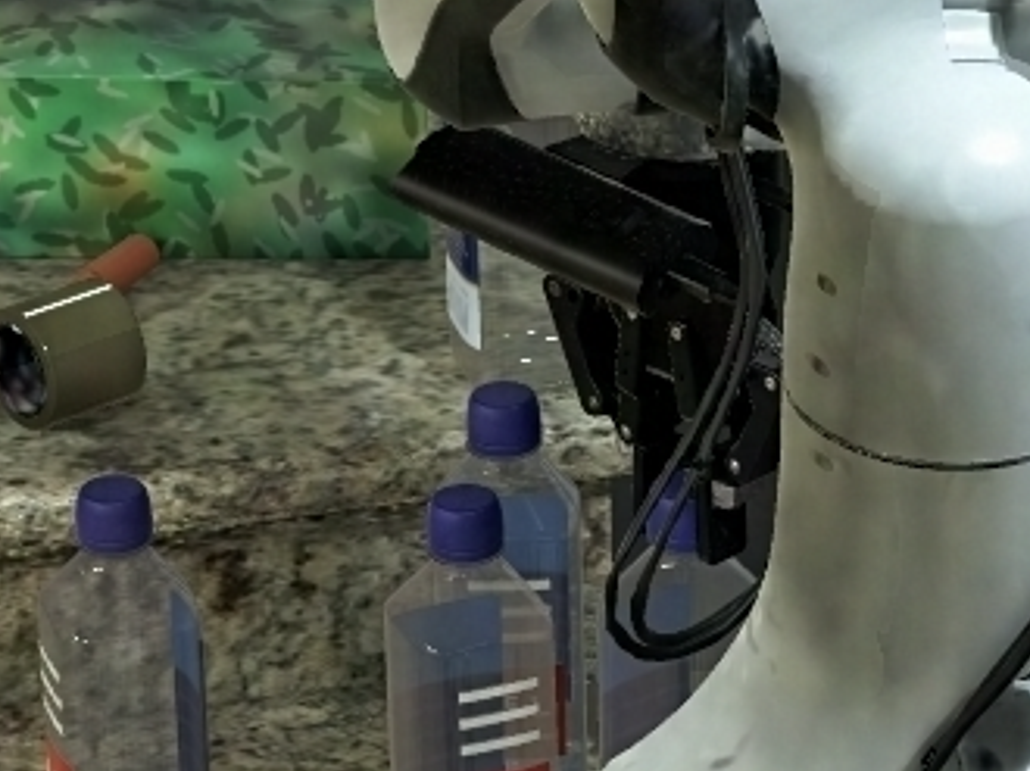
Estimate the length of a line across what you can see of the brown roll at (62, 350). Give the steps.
True size ≈ 5.3 cm
Opposite edges: (43, 293), (84, 411)
Size in the image = √((84 − 43)² + (411 − 293)²) = 125 px
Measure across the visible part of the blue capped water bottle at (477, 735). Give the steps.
True size ≈ 6.8 cm
Opposite edges: (390, 739), (555, 732)
Size in the image = √((555 − 390)² + (739 − 732)²) = 165 px
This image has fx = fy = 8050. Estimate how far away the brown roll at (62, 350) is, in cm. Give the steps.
Distance = focal length × true size ÷ size in the image = 8050 × 5.3 ÷ 125 = 341.3 cm
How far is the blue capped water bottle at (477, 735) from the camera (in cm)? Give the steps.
Distance = focal length × true size ÷ size in the image = 8050 × 6.8 ÷ 165 = 331.8 cm
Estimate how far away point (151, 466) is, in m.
3.39
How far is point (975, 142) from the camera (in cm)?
250.5
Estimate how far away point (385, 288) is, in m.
3.55
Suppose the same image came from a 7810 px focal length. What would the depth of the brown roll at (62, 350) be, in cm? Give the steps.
Distance = focal length × true size ÷ size in the image = 7810 × 5.3 ÷ 125 = 331.1 cm
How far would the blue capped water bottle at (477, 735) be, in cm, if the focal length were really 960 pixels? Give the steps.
Distance = focal length × true size ÷ size in the image = 960 × 6.8 ÷ 165 = 39.6 cm
